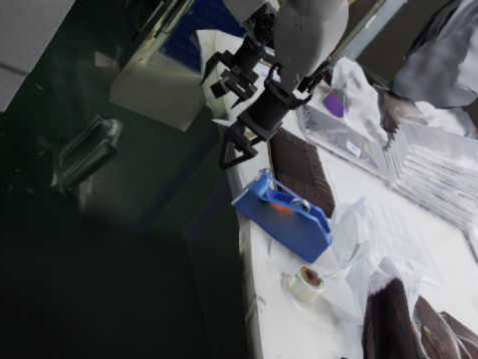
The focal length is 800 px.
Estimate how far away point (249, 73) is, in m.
1.92
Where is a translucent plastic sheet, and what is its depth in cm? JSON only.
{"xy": [352, 243], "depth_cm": 172.4}
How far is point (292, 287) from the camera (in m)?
1.64
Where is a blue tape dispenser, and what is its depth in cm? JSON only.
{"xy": [277, 217], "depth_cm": 173.5}
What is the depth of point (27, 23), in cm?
161.6
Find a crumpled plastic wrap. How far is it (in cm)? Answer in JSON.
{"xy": [358, 112], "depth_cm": 246.9}
